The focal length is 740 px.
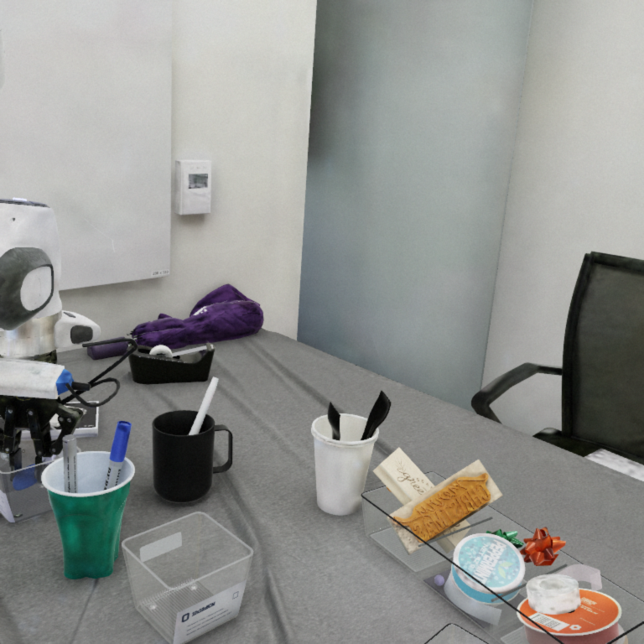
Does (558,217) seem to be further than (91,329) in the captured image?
Yes

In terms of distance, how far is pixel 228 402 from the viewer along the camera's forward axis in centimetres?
131.6

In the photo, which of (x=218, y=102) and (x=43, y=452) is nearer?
(x=43, y=452)

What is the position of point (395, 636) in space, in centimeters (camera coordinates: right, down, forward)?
(7.6, 32.5, 76.4)

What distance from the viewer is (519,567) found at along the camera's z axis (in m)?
0.80

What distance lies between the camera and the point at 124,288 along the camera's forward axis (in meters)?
1.56

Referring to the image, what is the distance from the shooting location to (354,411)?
1.31m

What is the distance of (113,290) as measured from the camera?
5.065 feet

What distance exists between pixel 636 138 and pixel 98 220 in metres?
1.63

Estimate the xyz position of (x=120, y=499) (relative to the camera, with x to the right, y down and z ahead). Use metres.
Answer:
(-0.218, 0.192, 0.799)

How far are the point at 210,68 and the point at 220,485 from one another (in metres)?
0.94

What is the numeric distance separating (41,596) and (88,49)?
0.98 m

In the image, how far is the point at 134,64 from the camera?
56.15 inches

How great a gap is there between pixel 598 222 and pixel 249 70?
1292mm

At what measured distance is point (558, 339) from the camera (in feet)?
8.29

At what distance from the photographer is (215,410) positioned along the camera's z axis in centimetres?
127.2
